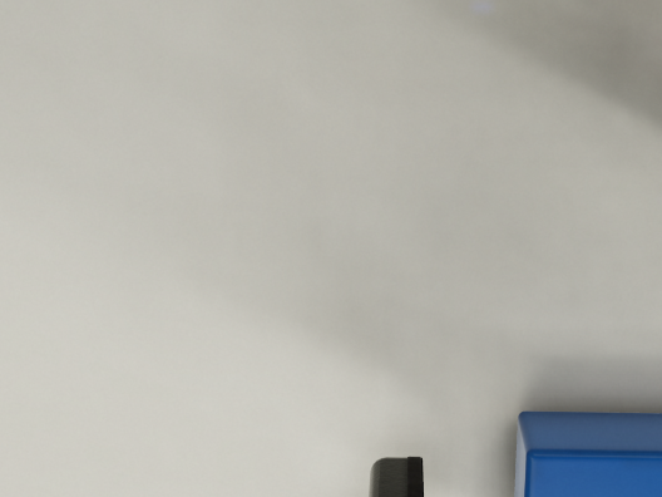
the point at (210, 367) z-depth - 17.9 cm
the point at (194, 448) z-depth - 18.2 cm
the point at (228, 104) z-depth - 17.0 cm
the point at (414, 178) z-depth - 17.1 cm
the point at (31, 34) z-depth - 16.9 cm
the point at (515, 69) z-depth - 16.7 cm
